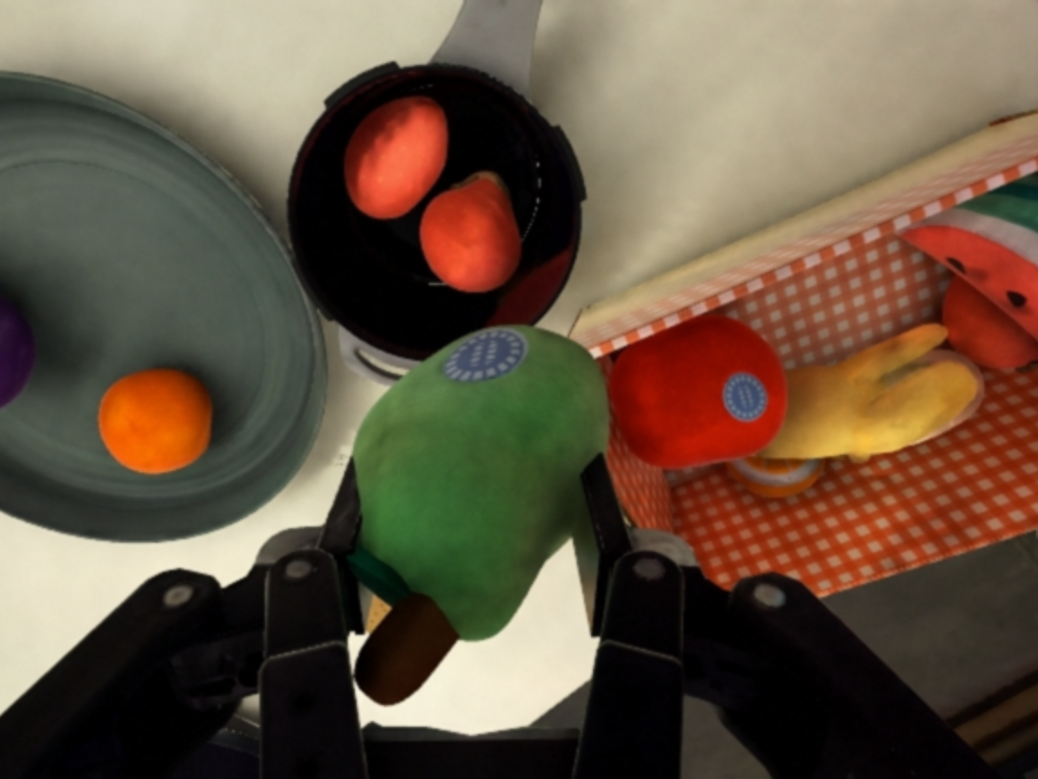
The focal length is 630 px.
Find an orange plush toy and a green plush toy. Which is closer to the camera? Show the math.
Orange plush toy: at (154, 433), depth ≈ 31.5 cm
Green plush toy: at (465, 522), depth ≈ 11.1 cm
Depths: 11.1 < 31.5
Closer: green plush toy
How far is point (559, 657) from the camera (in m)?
0.475
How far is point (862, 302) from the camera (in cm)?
33.5
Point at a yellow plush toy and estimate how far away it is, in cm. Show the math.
Position in the image: (891, 410)
Endpoints: (848, 359), (879, 452)
Span in pixels = sqrt((879 - 848)^2 + (452 - 359)^2) = 98 px
Physical span ≈ 4.9 cm
Depth = focal length * physical span / span in pixels = 630 * 4.9 / 98 = 31.5 cm
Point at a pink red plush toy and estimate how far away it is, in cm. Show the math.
Position in the image: (408, 168)
Endpoints: (395, 99), (395, 218)
Span in pixels = 218 - 99 = 119 px
Physical span ≈ 4.8 cm
Depth = focal length * physical span / span in pixels = 630 * 4.8 / 119 = 25.4 cm
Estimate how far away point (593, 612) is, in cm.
12.0
